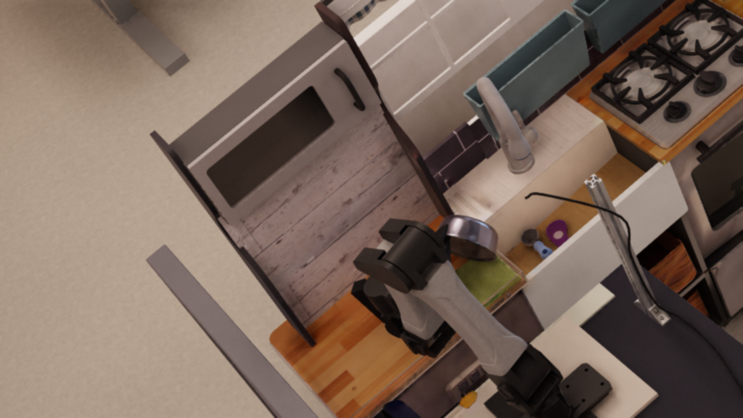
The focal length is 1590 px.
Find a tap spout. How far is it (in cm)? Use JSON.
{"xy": [487, 89], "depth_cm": 268.9}
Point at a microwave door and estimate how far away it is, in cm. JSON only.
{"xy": [264, 151], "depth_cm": 254.6}
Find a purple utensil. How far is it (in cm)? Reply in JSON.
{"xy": [555, 235], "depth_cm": 288.1}
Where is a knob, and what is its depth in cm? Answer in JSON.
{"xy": [703, 82], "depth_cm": 281.3}
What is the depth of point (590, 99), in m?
2.926
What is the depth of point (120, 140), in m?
4.260
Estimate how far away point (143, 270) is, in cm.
390.8
